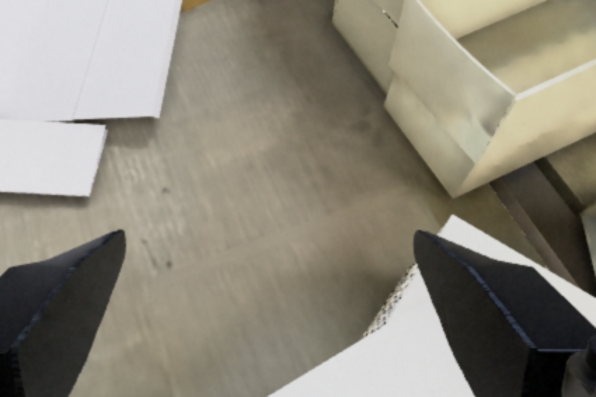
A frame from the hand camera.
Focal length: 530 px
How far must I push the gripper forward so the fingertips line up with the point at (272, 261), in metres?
roughly 0.141 m
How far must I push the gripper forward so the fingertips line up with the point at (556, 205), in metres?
roughly 0.171 m
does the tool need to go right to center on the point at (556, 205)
yes
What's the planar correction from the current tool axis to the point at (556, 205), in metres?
right 0.173 m; down 0.056 m
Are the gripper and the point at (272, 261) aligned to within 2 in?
no
